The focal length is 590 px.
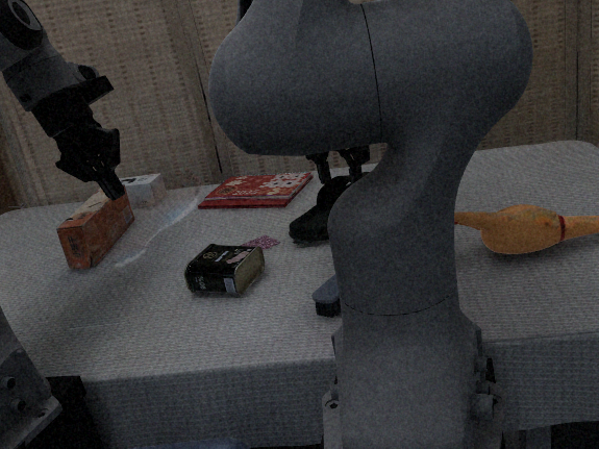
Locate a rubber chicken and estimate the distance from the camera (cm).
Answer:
(528, 234), 84.1 cm

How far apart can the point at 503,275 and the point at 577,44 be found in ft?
3.267

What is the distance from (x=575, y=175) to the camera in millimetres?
1124

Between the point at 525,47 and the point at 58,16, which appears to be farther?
the point at 58,16

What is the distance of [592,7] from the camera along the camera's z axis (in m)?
1.475

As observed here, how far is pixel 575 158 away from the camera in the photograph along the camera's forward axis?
47.50 inches

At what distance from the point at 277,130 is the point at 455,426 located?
274 mm

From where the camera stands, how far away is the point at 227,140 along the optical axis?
1630 mm

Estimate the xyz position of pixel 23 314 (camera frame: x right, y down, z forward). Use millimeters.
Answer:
(-454, 148, 1012)

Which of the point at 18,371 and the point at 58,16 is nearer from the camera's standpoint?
the point at 18,371

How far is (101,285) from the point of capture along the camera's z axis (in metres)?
1.058

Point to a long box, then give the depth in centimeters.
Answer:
(82, 232), 111.5 centimeters

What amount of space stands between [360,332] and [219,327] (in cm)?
37.6

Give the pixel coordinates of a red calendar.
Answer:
[278,190]

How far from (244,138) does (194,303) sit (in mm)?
527

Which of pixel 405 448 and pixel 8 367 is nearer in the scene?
pixel 405 448

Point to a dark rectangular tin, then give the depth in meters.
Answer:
(233, 269), 0.912 meters

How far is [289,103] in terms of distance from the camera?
1.412 ft

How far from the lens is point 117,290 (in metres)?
1.030

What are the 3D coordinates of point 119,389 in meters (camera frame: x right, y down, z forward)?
(-0.234, 0.215, 0.792)

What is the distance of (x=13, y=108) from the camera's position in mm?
1536
